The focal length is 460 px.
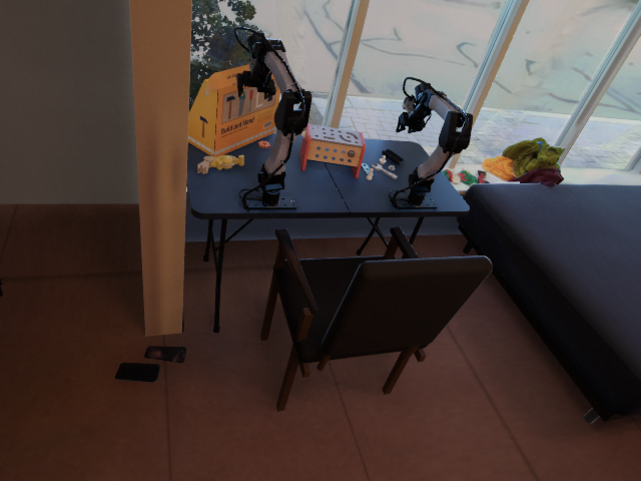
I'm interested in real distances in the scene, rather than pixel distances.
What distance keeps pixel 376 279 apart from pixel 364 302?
0.107 meters

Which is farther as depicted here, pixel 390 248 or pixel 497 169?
pixel 497 169

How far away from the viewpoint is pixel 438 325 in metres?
1.550

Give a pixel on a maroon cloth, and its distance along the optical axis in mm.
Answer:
[544, 177], 2988 mm

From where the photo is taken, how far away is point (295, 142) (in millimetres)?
2149

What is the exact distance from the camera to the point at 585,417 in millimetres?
2213

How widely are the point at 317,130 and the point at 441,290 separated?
0.916 m

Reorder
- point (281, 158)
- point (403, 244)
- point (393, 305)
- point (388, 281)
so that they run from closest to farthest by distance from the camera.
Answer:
1. point (388, 281)
2. point (393, 305)
3. point (281, 158)
4. point (403, 244)

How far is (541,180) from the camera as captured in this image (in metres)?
2.977

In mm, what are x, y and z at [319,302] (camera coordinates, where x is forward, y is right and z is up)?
(1775, -2, -235)

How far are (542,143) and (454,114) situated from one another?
1791 mm

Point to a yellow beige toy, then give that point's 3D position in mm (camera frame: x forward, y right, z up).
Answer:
(227, 159), at (1831, -365, 318)

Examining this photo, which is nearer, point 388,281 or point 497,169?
point 388,281

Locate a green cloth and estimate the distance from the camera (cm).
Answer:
(537, 150), 305.8 cm

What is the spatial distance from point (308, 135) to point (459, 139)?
0.606m

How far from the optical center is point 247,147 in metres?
2.025

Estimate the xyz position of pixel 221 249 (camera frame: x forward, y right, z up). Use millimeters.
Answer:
(1917, -407, -35)

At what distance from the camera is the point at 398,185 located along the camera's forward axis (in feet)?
6.709

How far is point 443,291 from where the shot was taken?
1.372 meters

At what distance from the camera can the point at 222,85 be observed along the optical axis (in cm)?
172.3
